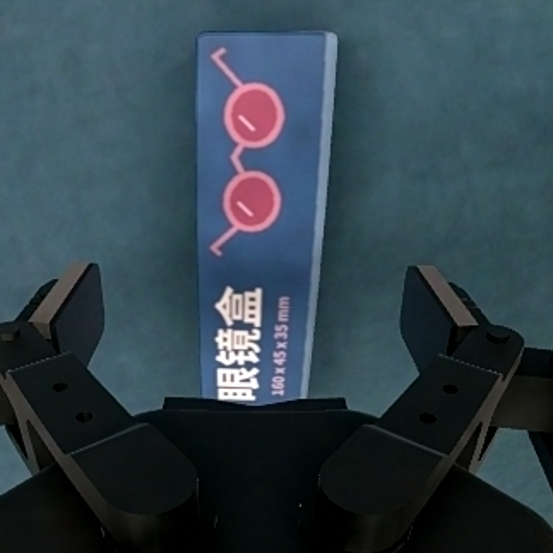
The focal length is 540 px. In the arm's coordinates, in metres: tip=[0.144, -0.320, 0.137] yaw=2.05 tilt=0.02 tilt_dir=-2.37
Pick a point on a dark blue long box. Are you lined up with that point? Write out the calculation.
Dark blue long box: at (259, 136)
Spot straight below the gripper: (252, 241)
Gap right in the picture: about 0.001 m
Gap up in the picture: about 0.038 m
Picture right, in the arm's axes = (cos(yaw), sin(yaw)) = (cos(2.05), sin(2.05)) = (-0.461, 0.887)
Picture up, in the arm's axes = (-sin(yaw), cos(yaw)) = (-0.887, -0.461)
Move = gap right * picture right + gap up * picture up = 0.001 * (-0.461, 0.887) + 0.038 * (-0.887, -0.461) = (-0.034, -0.017) m
Goal = tip + move = (0.144, -0.320) + (-0.034, -0.017) = (0.110, -0.337) m
Length of the move = sqrt((-0.034)^2 + (-0.017)^2) = 0.038 m
Lined up (within 0.02 m)? 0.038 >= 0.02, so no
